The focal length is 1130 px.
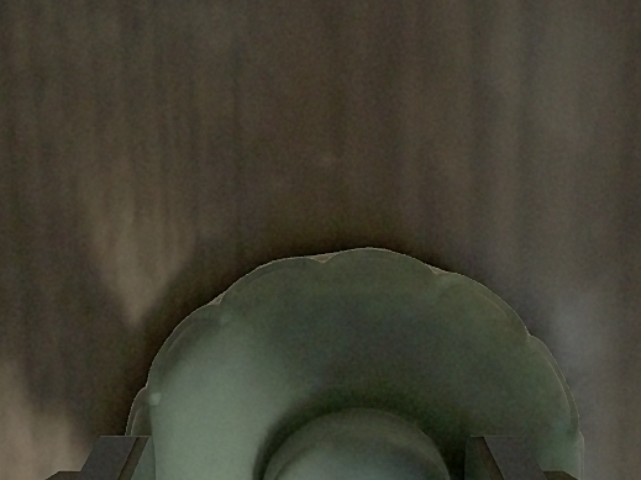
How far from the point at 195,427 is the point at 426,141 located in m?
0.053

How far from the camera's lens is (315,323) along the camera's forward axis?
0.153 metres

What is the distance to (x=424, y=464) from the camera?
14.8 cm

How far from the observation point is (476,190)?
16.8 centimetres

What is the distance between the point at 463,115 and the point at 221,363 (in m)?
0.050

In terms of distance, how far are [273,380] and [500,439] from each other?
3.1cm

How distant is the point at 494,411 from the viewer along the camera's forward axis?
156mm

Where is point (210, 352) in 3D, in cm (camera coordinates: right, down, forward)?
(-1.5, 1.5, 15.4)

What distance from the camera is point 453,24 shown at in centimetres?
16.4

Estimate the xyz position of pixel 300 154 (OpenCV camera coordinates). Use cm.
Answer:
(-0.3, -1.2, 16.7)

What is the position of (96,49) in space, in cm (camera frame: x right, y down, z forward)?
(-3.2, -2.8, 16.3)

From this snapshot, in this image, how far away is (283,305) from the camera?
0.154m

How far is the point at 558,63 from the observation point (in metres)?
0.165

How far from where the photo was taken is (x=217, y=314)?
155 mm

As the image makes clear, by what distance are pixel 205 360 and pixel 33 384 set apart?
3.3 centimetres

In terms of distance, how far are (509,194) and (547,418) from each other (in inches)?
1.32

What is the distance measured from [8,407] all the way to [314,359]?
0.051 metres

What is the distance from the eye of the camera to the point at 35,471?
174 millimetres
